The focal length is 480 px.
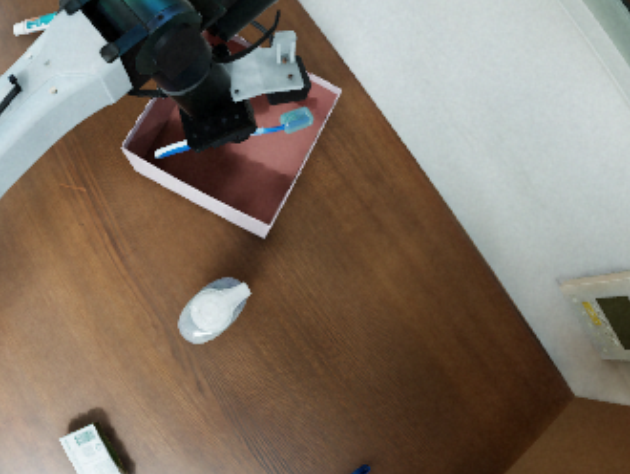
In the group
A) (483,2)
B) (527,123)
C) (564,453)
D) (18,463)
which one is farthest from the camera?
(564,453)

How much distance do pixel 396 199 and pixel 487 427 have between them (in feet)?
1.162

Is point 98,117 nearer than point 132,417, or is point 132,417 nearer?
point 132,417

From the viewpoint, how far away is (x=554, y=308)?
58.2 centimetres

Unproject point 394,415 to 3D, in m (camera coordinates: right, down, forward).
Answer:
(0.100, 0.238, 0.606)

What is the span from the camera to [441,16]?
44.7cm

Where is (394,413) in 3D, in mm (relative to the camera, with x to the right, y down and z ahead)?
(100, 236, 606)

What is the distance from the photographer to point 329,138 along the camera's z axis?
0.648 m

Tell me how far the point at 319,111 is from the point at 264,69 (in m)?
0.207

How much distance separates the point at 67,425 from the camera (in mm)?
527

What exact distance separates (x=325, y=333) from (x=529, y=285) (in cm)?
28.1

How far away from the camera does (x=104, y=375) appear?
1.793ft

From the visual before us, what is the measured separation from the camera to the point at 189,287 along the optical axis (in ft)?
1.917

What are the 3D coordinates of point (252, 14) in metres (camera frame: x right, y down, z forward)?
(-0.055, -0.182, 0.369)

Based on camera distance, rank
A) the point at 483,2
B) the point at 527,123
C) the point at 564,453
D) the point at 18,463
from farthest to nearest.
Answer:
the point at 564,453
the point at 18,463
the point at 527,123
the point at 483,2

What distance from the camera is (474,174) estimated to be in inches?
22.40

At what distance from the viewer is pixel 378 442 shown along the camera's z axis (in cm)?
59.6

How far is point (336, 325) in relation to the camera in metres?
0.611

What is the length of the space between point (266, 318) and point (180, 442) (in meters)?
0.194

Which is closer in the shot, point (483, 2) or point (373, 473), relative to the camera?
point (483, 2)

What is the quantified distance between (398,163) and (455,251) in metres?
0.148

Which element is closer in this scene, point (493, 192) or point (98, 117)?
point (493, 192)

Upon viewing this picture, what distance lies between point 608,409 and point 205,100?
656 mm
